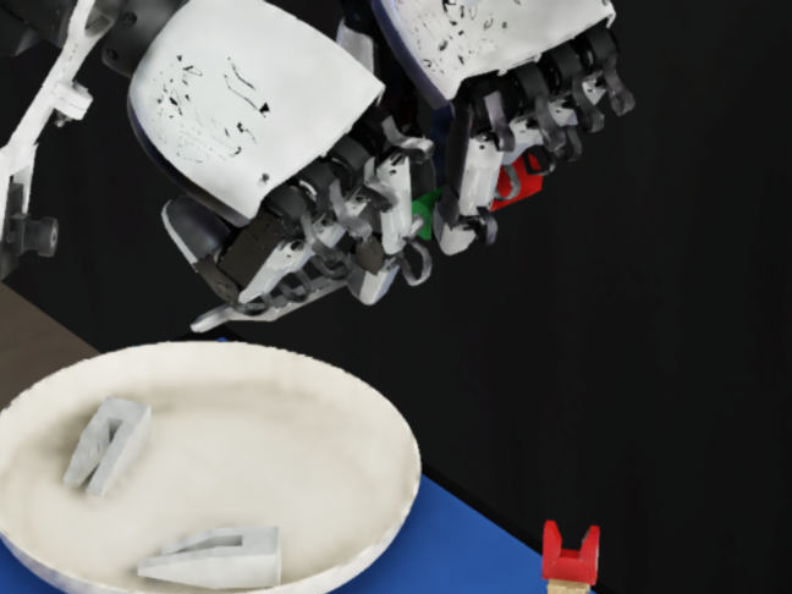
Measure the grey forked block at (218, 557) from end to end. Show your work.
True size ≈ 6.1 cm
Endpoints: (141, 559), (280, 556)
Apparent size = √((280 - 141)² + (559 - 556)²) = 139 px
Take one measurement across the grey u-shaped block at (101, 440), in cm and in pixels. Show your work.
True size ≈ 2.8 cm
Endpoints: (83, 429), (134, 461)
Apparent size = √((134 - 83)² + (461 - 429)²) = 60 px
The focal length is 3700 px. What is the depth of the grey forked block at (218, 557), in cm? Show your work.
Distance from the camera = focal length · true size / apparent size = 3700 · 6.1 / 139 = 162.4 cm
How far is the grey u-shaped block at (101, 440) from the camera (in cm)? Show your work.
Distance from the camera = focal length · true size / apparent size = 3700 · 2.8 / 60 = 172.7 cm
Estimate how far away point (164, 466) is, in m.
1.679
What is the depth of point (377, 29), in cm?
163.3
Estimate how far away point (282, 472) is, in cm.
167.6
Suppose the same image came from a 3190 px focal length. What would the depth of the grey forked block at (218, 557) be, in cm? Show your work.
Distance from the camera = focal length · true size / apparent size = 3190 · 6.1 / 139 = 140.0 cm
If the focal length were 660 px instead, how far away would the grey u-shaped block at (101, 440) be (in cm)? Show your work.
Distance from the camera = focal length · true size / apparent size = 660 · 2.8 / 60 = 30.8 cm
